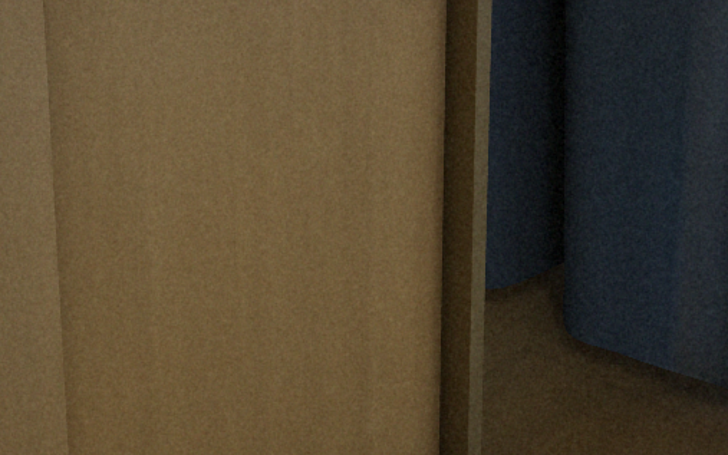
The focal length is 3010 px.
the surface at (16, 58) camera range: 1.62 m.
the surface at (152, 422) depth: 1.85 m.
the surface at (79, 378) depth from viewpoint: 1.78 m.
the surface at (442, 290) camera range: 2.07 m.
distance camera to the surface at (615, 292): 2.33 m.
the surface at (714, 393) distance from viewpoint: 2.34 m.
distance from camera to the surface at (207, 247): 1.84 m.
